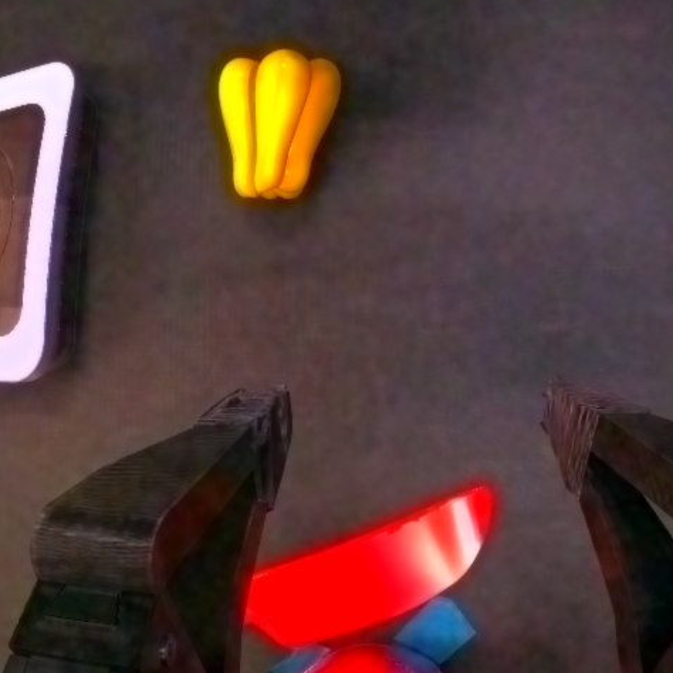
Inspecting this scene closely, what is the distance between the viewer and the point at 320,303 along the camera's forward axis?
0.25m

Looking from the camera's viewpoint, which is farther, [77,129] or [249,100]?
[77,129]

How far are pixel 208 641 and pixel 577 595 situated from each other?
0.18 metres

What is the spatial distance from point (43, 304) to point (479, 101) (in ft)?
0.68

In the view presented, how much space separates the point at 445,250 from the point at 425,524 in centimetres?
11.1

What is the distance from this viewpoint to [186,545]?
0.09 metres

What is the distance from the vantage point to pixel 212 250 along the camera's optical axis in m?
0.27

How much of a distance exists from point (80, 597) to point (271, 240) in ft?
0.66

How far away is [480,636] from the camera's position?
227 millimetres

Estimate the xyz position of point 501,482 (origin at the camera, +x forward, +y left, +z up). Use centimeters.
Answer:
(23.1, -6.6, -5.8)

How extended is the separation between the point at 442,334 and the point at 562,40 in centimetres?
14.5

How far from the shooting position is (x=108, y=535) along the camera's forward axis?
0.245ft

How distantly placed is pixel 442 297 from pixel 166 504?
17.8 centimetres

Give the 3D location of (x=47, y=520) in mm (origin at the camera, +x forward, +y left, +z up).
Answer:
(76, 41, -25)

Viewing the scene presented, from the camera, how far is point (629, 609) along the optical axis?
97mm

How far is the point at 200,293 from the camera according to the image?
0.27 meters

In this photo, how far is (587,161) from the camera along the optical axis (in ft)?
0.76

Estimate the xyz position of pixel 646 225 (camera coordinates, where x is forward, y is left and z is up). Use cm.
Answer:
(22.5, -12.7, 4.7)

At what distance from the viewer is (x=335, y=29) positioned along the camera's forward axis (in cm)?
26.1
